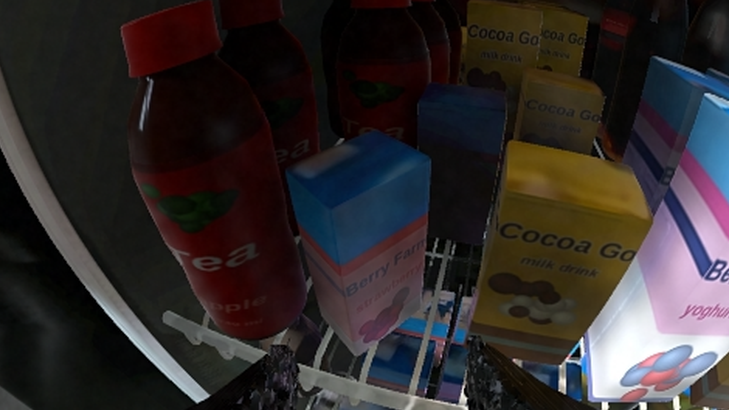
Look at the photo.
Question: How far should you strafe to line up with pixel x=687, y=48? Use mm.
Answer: 240 millimetres right

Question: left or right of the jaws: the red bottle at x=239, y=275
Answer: left

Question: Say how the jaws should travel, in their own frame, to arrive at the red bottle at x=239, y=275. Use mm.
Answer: 49 millimetres left, 12 millimetres up, 26 millimetres forward

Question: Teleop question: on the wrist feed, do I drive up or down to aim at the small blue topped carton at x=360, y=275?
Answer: up

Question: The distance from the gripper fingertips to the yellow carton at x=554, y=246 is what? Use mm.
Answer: 61 millimetres

